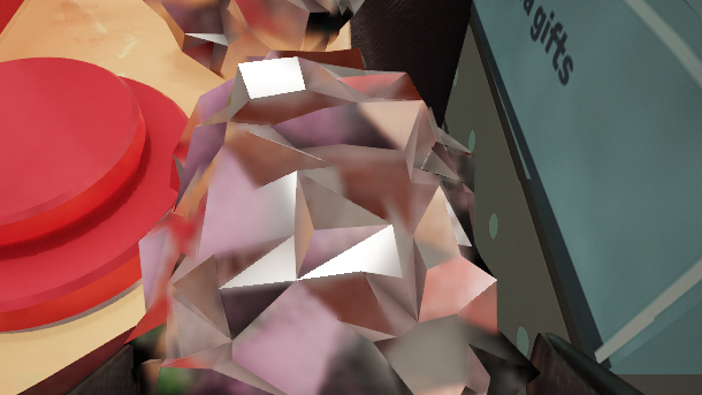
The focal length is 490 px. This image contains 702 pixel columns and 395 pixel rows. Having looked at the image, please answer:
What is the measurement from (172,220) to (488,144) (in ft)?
1.04

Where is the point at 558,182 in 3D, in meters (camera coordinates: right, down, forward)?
(0.115, -0.008, 0.274)

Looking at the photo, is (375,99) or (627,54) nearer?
(375,99)

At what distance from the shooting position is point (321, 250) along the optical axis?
75 millimetres

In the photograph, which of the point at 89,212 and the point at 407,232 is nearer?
the point at 407,232

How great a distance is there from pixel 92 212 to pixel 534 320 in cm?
25.2

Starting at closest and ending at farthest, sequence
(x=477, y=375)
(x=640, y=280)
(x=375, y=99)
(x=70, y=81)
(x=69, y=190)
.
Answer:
(x=477, y=375) < (x=375, y=99) < (x=69, y=190) < (x=70, y=81) < (x=640, y=280)

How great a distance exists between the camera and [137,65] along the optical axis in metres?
0.21

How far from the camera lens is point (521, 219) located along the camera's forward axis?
317 mm

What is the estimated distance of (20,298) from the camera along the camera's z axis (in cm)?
12.0

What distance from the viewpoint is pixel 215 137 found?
9.6 cm

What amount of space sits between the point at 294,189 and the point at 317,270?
0.01 meters

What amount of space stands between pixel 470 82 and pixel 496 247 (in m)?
0.15

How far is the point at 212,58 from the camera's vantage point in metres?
0.20

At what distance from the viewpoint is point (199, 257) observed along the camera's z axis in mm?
81

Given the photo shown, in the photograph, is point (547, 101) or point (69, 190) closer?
point (69, 190)

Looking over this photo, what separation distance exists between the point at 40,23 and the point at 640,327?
296 millimetres

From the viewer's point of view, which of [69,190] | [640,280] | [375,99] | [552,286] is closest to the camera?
[375,99]

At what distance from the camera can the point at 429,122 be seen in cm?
10.3

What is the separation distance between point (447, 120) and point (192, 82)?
35.2cm

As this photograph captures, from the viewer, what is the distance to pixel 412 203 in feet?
0.28

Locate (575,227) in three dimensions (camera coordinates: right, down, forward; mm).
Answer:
(116, 15, 256)

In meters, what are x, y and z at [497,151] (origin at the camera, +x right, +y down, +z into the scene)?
(0.107, -0.034, 0.363)
